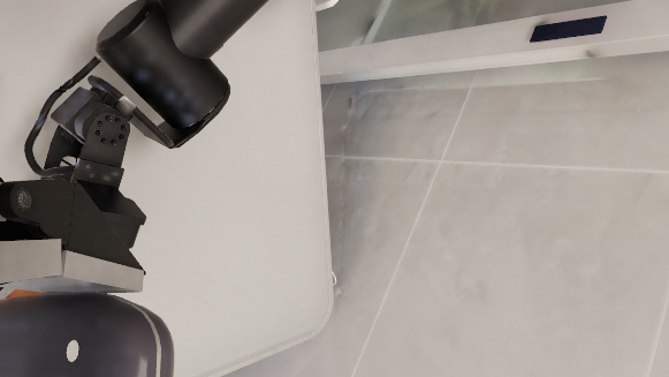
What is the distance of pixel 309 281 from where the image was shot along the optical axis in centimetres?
91.8

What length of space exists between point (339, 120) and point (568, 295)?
2.287ft

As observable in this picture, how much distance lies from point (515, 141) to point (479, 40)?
179 millimetres

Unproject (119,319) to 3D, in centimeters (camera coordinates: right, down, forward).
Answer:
(-5.1, 3.1, 13.1)

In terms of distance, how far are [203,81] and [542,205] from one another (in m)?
0.544

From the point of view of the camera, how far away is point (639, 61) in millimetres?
849

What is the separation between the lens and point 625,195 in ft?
2.484

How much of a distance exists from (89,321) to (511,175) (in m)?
0.839

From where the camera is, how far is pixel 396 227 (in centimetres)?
100.2

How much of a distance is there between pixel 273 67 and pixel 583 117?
489mm

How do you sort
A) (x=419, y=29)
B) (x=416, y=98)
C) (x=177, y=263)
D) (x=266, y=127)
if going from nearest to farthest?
(x=177, y=263)
(x=266, y=127)
(x=419, y=29)
(x=416, y=98)

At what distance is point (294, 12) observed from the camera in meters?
0.855

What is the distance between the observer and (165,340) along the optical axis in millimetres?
133

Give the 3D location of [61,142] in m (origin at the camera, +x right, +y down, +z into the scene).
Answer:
(-0.272, -0.046, 0.553)

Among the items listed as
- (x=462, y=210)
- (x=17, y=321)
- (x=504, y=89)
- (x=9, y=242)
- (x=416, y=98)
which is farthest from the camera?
(x=416, y=98)

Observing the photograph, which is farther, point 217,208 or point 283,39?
point 283,39

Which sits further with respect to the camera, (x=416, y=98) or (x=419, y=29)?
(x=416, y=98)

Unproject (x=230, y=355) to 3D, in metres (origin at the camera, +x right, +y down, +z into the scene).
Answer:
(-0.156, 0.251, 0.829)

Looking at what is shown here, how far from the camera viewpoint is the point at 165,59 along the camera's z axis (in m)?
0.518

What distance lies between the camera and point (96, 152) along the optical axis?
48.6 cm

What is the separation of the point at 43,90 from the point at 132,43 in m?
0.205

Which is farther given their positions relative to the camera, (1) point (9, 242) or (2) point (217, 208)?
(2) point (217, 208)

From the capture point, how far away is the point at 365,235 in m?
1.043
